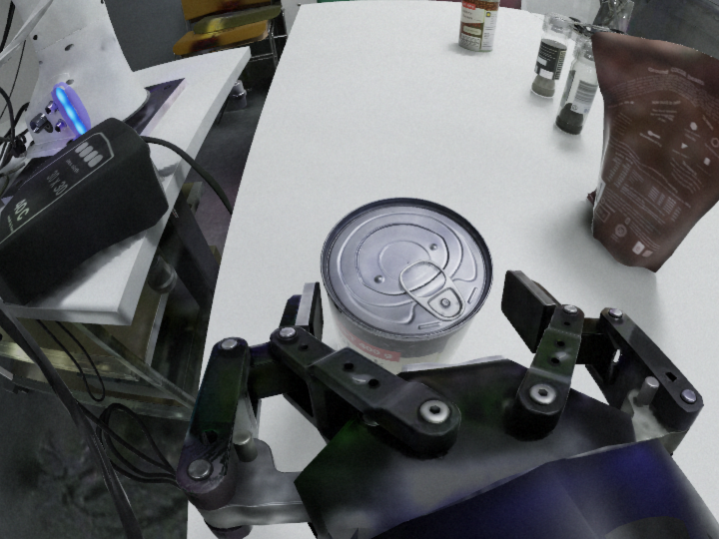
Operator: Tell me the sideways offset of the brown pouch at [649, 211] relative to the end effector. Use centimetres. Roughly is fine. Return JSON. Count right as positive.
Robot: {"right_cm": 23}
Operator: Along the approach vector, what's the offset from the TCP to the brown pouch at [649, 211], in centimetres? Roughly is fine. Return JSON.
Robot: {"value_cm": 7}
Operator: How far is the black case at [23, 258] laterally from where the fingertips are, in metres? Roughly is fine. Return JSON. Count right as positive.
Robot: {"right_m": -0.31}
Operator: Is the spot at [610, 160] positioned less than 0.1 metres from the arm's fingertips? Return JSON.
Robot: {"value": false}
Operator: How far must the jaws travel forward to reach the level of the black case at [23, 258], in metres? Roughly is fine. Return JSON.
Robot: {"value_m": 0.05}
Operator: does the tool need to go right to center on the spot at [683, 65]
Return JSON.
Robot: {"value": true}
